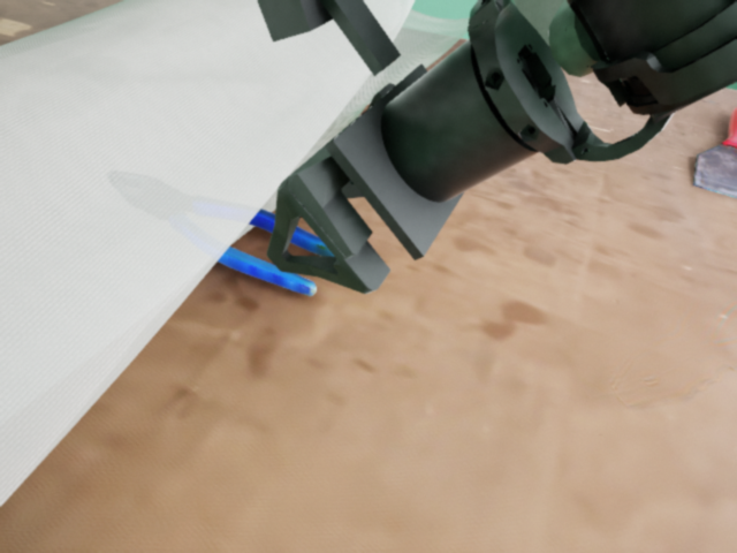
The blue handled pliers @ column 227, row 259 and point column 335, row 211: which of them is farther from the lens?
blue handled pliers @ column 227, row 259
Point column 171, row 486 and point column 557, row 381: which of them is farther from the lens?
point column 557, row 381
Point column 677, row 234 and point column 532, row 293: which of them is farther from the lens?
point column 677, row 234
